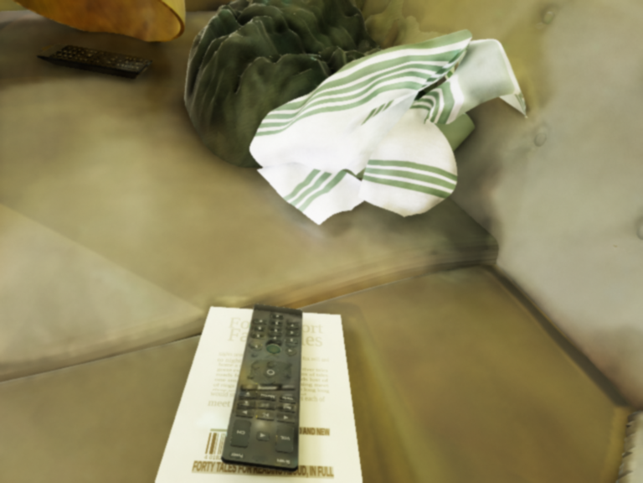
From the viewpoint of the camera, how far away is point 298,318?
1.427 ft

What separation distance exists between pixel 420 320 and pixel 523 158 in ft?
0.824

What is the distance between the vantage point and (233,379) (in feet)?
1.224

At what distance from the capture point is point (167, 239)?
518 millimetres

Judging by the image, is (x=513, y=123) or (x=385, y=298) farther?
(x=513, y=123)

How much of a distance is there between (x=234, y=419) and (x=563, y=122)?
0.489 metres

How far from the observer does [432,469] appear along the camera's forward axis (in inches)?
15.35

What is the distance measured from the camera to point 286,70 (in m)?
0.616

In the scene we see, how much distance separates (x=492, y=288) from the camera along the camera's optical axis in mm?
578

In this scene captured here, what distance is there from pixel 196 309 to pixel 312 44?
0.458 metres

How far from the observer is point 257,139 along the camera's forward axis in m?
0.567

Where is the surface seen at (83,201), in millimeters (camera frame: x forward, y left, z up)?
(534, 262, 44)

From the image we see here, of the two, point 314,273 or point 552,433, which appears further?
point 314,273

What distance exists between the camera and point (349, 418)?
0.348m

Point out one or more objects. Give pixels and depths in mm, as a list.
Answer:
- black remote control (266, 355): 377 mm

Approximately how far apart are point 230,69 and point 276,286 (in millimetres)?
292

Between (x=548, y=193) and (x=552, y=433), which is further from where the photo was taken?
(x=548, y=193)

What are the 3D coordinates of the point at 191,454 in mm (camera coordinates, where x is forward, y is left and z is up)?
(305, 82, -133)
